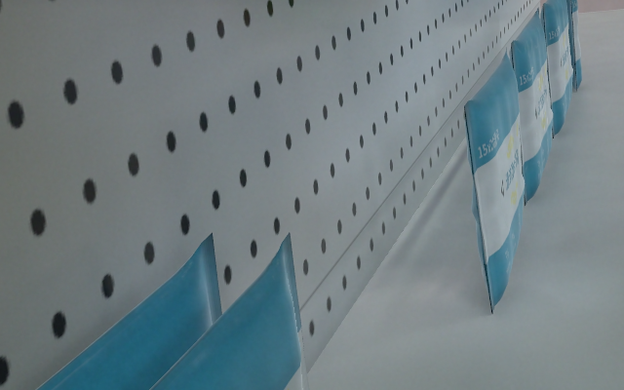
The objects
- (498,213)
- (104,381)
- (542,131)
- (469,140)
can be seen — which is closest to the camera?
(104,381)

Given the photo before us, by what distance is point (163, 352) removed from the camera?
0.257 meters

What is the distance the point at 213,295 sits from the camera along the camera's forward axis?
0.985 ft

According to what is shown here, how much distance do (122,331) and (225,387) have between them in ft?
0.098

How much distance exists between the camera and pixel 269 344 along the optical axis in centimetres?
25.5

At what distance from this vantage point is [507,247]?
0.463 metres

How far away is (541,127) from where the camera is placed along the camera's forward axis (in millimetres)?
612

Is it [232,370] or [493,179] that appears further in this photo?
[493,179]

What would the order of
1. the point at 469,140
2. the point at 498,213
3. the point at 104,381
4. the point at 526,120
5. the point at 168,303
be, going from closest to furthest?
the point at 104,381 → the point at 168,303 → the point at 469,140 → the point at 498,213 → the point at 526,120

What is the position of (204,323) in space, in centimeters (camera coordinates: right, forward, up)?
(-2.7, 28.0, -3.2)

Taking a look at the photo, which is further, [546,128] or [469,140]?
[546,128]

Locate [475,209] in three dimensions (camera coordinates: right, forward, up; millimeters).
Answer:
(65, 446, -6)

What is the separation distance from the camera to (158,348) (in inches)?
10.06

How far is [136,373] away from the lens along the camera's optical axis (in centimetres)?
24.5

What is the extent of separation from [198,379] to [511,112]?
30.1 cm

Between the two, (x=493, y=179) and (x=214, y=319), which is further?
(x=493, y=179)

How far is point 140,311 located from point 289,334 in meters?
0.036

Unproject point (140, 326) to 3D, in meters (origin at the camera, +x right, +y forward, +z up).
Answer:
(-0.038, 0.252, -0.029)

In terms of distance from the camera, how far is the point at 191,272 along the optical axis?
0.920ft

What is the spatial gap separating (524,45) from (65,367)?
395mm

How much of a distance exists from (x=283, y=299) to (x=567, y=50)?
549 mm

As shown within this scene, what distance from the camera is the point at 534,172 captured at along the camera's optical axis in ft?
1.913

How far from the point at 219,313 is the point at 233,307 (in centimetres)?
5.7
